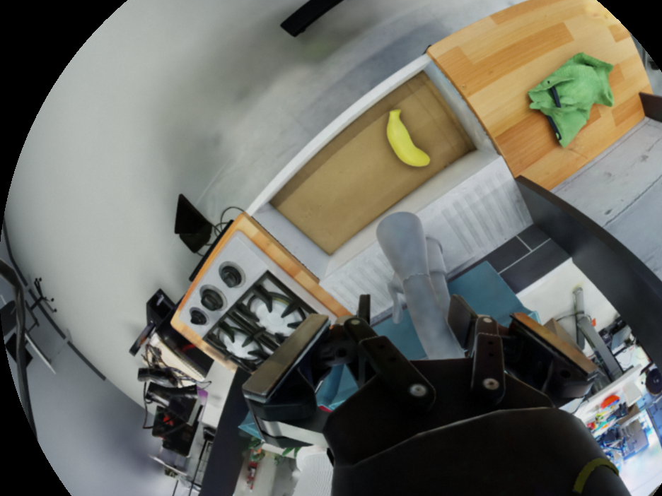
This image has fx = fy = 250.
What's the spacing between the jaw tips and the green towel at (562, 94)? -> ~326 millimeters
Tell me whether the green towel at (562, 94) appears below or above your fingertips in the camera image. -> above
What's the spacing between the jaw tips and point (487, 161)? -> ~246 millimeters
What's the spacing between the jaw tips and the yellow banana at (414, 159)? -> ~254 millimeters
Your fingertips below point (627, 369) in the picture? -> no
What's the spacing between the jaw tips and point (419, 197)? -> ~239 millimeters
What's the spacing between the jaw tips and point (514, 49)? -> ~335 millimeters
